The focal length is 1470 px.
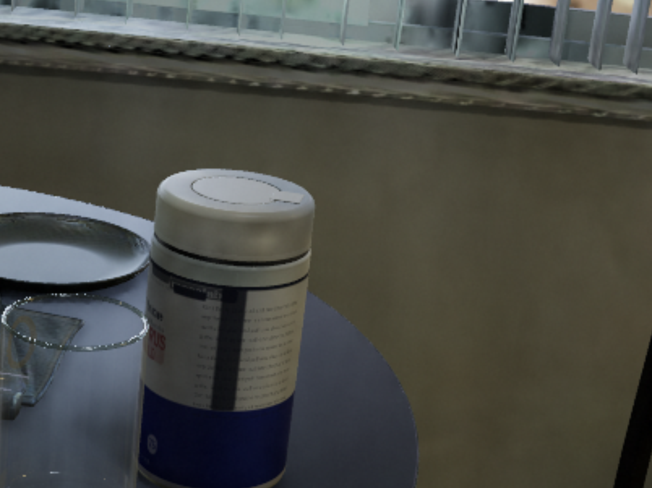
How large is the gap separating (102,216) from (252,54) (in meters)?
0.399

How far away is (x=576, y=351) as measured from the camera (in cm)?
209.8

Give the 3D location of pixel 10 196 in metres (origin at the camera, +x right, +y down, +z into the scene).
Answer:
(-0.341, -0.051, 1.588)

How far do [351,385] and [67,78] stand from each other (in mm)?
832

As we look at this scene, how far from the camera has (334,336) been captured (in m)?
1.316

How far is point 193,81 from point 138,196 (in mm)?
173

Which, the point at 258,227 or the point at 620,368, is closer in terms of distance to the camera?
the point at 258,227

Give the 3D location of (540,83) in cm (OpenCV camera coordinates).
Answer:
(28.1, -21.0, 192.4)

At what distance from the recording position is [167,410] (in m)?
0.992

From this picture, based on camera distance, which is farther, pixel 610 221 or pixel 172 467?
pixel 610 221

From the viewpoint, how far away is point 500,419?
2.121 meters

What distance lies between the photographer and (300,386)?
1203 mm

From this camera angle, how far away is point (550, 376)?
6.913 ft

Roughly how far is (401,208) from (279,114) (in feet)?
0.700

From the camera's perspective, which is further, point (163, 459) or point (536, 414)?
point (536, 414)

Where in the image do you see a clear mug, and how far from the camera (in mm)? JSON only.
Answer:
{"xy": [47, 351], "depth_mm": 848}

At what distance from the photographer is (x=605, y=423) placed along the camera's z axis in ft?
7.025

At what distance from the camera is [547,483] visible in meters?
2.164
